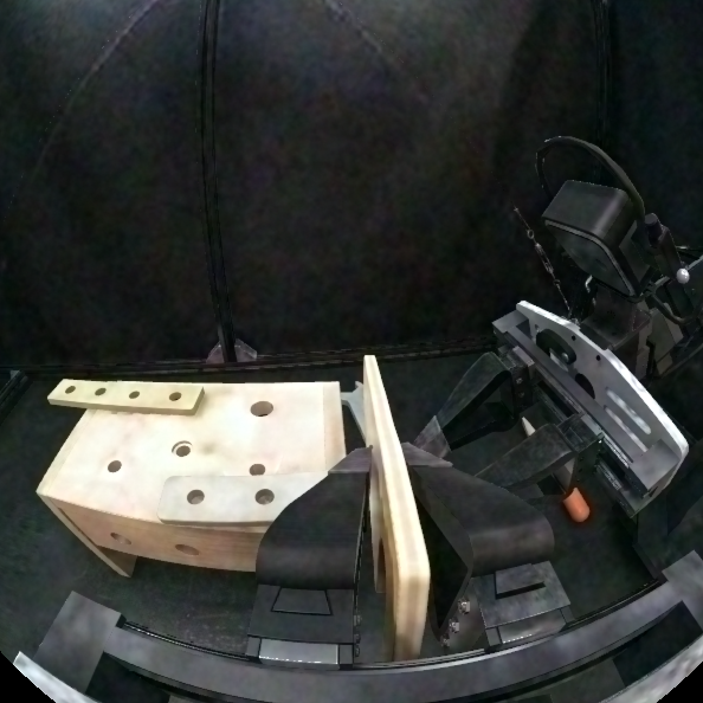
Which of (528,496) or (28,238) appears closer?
(528,496)

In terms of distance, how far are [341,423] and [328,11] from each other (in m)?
0.452

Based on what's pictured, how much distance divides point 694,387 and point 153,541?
2.057ft

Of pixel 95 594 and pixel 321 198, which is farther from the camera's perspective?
pixel 321 198

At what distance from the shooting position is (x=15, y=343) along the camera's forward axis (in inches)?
15.38

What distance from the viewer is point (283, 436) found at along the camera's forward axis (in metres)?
0.205

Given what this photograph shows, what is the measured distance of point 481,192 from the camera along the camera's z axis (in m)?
0.407

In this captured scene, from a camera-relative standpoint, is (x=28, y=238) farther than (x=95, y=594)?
Yes

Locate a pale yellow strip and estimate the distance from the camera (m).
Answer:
(109, 394), 0.213 m

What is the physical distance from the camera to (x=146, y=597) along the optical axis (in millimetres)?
192

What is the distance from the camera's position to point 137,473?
6.53 inches

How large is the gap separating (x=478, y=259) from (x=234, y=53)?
0.441 metres

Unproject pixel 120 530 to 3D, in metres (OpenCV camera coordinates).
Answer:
(-0.143, 0.115, 0.154)

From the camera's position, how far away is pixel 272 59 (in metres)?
0.277

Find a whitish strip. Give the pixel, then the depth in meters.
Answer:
(239, 503), 0.152 meters

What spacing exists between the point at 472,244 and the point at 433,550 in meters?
0.445

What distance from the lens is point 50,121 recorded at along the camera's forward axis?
239 millimetres

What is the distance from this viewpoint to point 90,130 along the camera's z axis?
26.8 centimetres

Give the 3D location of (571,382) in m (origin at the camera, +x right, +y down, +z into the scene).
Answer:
(0.115, 0.019, 0.149)
